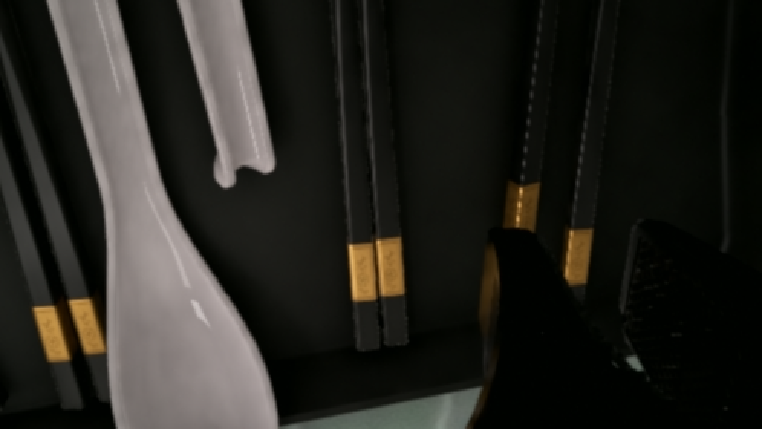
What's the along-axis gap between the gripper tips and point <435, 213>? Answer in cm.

~5.2 centimeters

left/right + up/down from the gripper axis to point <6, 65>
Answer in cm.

left by 11.6 centimeters, then up by 3.0 centimeters

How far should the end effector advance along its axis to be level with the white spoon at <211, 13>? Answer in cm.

~4.2 centimeters

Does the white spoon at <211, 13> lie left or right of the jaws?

left

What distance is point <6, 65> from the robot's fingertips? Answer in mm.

~128 millimeters

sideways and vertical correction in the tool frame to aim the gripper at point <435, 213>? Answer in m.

left by 0.019 meters, then down by 0.016 meters

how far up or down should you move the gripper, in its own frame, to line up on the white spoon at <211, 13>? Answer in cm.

up by 4.1 centimeters

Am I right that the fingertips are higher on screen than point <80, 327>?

yes

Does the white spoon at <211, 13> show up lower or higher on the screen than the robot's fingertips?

higher

